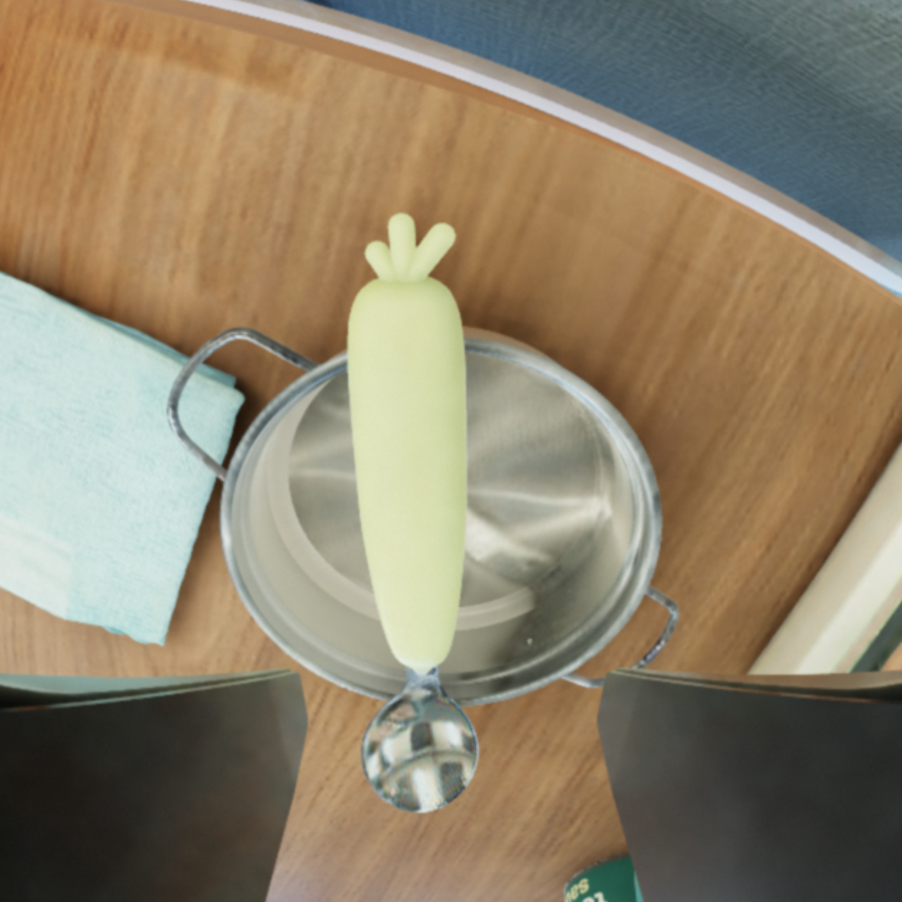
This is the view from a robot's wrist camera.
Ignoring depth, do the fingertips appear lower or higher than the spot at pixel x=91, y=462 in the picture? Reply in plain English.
The fingertips are lower in the picture.

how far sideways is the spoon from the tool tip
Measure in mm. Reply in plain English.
Estimate: 7 mm left.

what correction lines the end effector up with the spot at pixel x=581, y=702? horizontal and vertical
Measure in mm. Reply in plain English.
The offset is 44 mm right and 95 mm down.

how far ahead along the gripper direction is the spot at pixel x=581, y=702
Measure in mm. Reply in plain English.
Approximately 84 mm.

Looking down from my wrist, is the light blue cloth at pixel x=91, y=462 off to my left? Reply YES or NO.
YES

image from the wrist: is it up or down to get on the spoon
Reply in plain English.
Move up in the image.

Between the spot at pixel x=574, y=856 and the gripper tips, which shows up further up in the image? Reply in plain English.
The gripper tips are further up in the image.

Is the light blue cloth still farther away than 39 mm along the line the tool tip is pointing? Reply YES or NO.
YES

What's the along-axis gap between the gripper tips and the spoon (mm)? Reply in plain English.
Still 37 mm.

